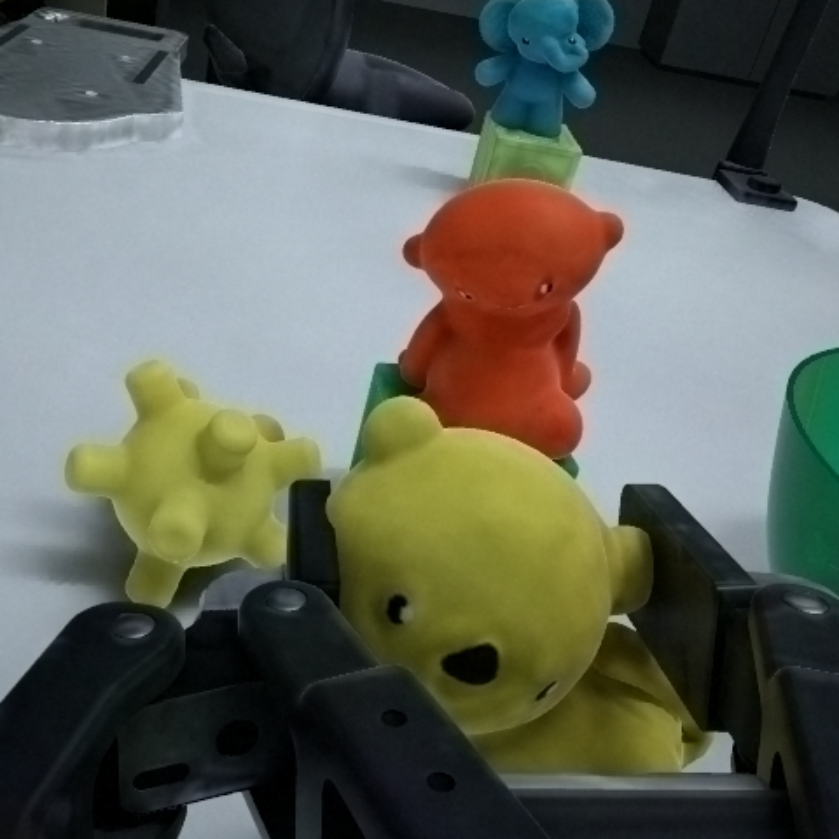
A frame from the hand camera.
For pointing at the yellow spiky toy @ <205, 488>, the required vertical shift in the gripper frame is down.
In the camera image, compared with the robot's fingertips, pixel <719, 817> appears lower.
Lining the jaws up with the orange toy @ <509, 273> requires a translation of 0.029 m right and 0.024 m up.
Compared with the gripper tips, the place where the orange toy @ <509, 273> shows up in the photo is higher.
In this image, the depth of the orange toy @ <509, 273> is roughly 0.264 m.
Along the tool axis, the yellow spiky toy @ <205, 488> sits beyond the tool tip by 0.094 m.
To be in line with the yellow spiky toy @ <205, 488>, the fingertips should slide 0.056 m left.
